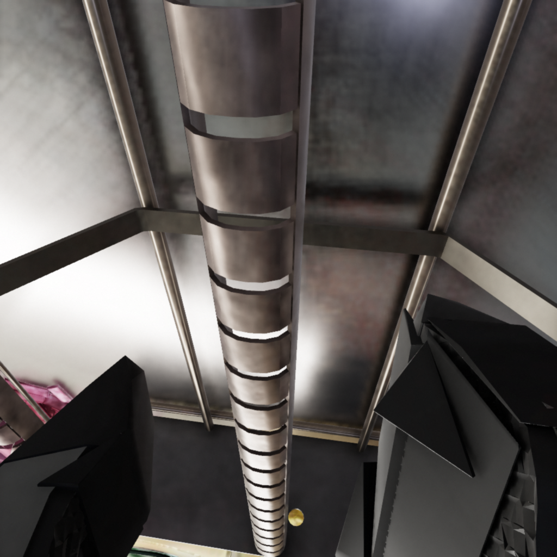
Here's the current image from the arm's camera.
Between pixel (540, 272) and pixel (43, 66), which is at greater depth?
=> I'd go with pixel (540, 272).
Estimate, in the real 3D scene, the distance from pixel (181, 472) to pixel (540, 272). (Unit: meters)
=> Roughly 0.191 m in a straight line.
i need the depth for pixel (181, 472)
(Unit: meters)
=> It's about 0.213 m away.
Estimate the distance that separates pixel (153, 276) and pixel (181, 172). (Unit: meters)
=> Roughly 0.051 m.
